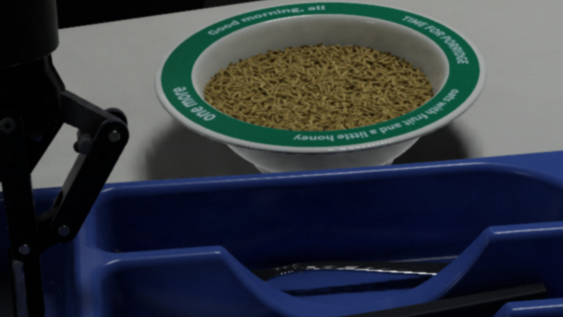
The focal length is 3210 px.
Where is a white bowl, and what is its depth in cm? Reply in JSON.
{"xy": [357, 21], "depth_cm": 167.1}
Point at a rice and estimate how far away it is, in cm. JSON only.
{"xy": [316, 54], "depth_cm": 166.4}
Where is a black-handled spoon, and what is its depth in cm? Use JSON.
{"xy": [415, 313], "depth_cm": 146.6}
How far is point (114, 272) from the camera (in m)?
1.455
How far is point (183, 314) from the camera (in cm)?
146.9
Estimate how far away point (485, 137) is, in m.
1.658
